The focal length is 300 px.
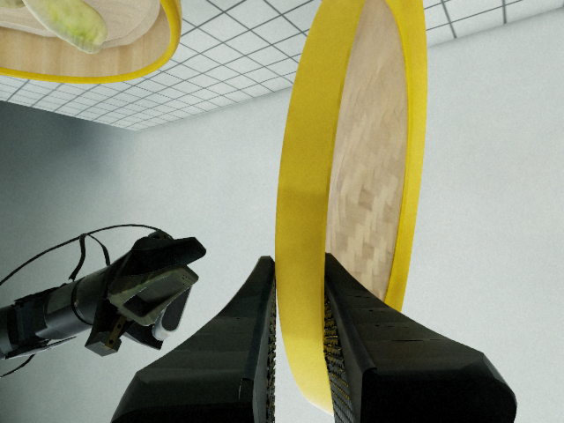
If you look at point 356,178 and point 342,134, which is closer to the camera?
point 342,134

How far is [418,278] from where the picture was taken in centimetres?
38.2

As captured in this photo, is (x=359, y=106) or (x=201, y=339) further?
(x=359, y=106)

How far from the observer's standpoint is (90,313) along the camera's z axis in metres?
0.30

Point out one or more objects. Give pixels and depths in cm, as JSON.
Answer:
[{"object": "green dumpling", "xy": [70, 25], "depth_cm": 22.1}]

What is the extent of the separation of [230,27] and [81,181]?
3.521 feet

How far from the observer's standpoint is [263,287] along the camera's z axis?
0.09 meters

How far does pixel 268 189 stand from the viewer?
54.4 cm

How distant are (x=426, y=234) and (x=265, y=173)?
0.950 ft

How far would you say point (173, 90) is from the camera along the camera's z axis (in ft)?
1.78

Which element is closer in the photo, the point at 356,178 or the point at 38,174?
the point at 356,178

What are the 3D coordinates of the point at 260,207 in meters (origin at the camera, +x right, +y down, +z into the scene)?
(-0.040, -0.007, 0.556)

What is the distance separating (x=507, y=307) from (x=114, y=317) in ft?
1.32

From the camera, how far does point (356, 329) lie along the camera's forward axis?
6.4 cm

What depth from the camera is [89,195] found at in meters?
1.10

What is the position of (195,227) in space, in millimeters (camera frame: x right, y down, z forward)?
(-198, 37, 684)

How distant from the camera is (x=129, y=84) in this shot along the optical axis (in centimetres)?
51.9

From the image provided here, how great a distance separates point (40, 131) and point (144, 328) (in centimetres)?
166.4
